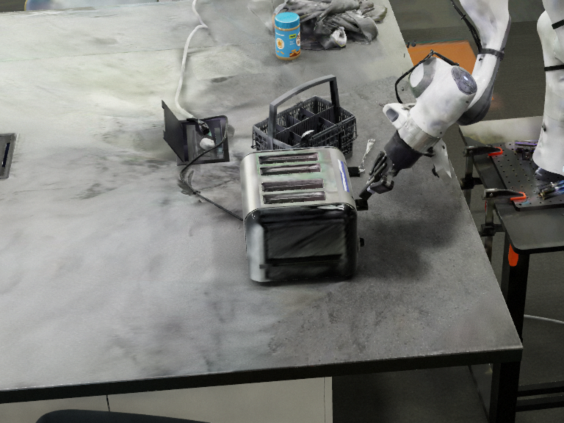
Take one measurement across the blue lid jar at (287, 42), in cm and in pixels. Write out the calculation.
Physical size ≈ 7.3 cm
Edge pixels: (275, 42), (300, 42)
Apparent size = 300 − 275 = 25 px
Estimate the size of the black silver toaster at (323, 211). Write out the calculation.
Physical size ≈ 27.4 cm
Edge pixels: (243, 217), (367, 209)
Apparent size = √((367 − 243)² + (217 − 209)²) = 124 px
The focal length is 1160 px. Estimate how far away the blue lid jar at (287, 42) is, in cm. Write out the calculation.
Distance from the camera = focal length × physical size ÷ apparent size = 1160 × 7.3 ÷ 25 = 338.7 cm
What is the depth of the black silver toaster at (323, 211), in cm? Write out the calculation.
Distance from the camera = focal length × physical size ÷ apparent size = 1160 × 27.4 ÷ 124 = 256.3 cm
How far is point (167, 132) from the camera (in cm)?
298.2
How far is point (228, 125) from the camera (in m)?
3.126
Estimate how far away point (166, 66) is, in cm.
341.9
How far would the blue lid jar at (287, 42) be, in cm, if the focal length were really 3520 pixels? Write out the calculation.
Distance from the camera = focal length × physical size ÷ apparent size = 3520 × 7.3 ÷ 25 = 1027.8 cm
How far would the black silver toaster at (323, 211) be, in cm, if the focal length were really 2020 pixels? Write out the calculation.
Distance from the camera = focal length × physical size ÷ apparent size = 2020 × 27.4 ÷ 124 = 446.4 cm
